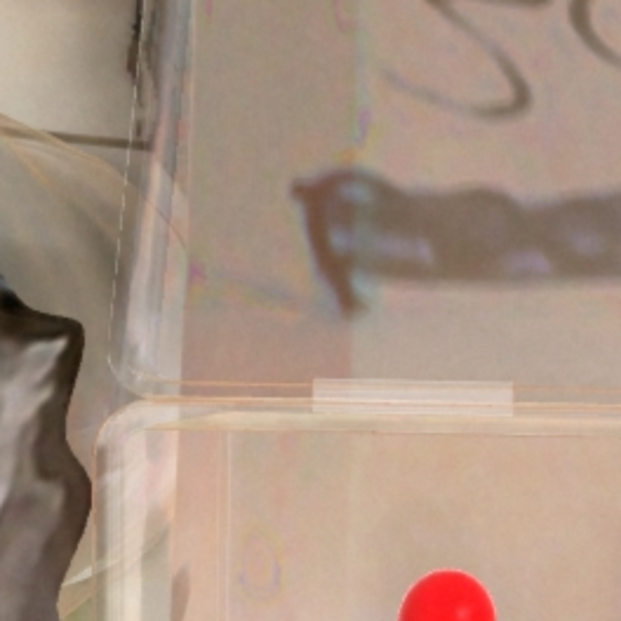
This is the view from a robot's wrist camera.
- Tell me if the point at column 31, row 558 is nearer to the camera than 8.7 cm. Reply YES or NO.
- NO
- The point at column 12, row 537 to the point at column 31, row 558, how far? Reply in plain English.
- Estimated: 0.7 cm.
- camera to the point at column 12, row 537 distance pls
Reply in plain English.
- 17.1 cm, roughly.
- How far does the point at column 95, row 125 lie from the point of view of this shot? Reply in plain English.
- About 48.7 cm from the camera.
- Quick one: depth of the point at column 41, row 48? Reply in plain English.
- 49.0 cm or so.
